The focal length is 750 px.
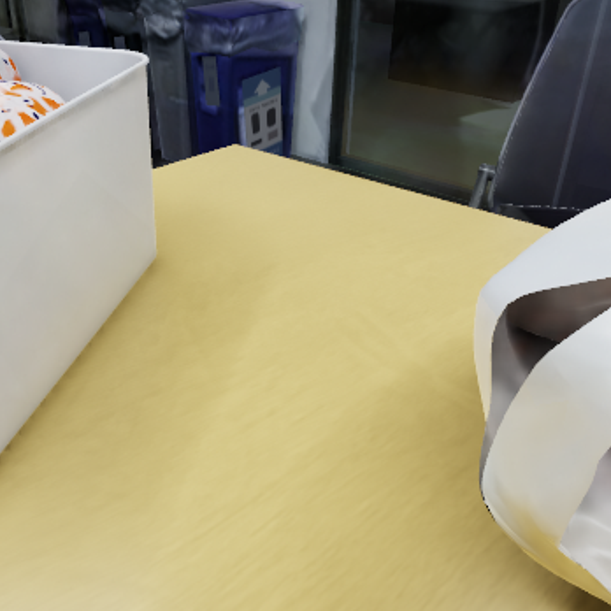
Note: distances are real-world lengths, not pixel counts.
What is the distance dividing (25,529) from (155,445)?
3.71 inches

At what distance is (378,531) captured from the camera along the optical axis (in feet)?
1.263

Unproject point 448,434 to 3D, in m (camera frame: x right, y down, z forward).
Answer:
(0.090, 0.082, 0.466)

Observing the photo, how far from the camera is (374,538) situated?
380mm

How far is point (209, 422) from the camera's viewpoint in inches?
18.35

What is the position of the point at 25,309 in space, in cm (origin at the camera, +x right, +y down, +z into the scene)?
(-16.6, 0.4, 44.3)

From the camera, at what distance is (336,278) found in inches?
26.14

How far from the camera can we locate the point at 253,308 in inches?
23.93

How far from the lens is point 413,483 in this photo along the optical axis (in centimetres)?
42.1

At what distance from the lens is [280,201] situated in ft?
2.728

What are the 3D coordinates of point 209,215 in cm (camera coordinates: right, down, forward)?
(-9.8, -8.8, 78.7)

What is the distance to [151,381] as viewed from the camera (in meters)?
0.505

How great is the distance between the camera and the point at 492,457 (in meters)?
0.318
